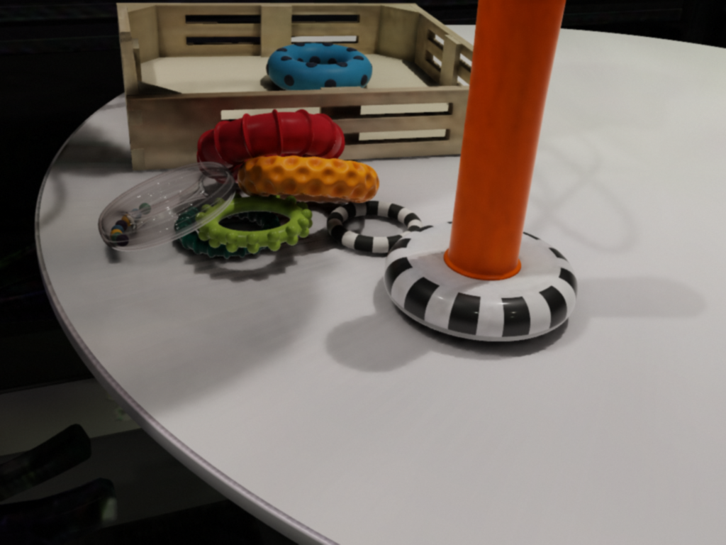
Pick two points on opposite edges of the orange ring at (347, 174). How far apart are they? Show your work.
Actual size ~ 8.6 cm
Opposite edges: (237, 175), (379, 183)
Apparent size = sqrt((379 - 237)**2 + (183 - 175)**2) = 142 px
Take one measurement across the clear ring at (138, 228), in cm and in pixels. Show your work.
Actual size ~ 8.1 cm
Opposite edges: (102, 239), (231, 174)
Apparent size = sqrt((231 - 102)**2 + (239 - 174)**2) = 144 px
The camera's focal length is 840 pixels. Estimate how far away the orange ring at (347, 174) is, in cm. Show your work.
Depth = focal length * actual size / apparent size = 840 * 8.6 / 142 = 50.9 cm
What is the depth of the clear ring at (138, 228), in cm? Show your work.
Depth = focal length * actual size / apparent size = 840 * 8.1 / 144 = 47.2 cm
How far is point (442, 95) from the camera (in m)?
0.625
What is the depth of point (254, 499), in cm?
32.9
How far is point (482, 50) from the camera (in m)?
0.390
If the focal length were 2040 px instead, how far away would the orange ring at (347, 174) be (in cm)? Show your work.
Depth = focal length * actual size / apparent size = 2040 * 8.6 / 142 = 123.5 cm
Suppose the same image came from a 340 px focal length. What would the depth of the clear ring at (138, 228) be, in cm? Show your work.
Depth = focal length * actual size / apparent size = 340 * 8.1 / 144 = 19.1 cm
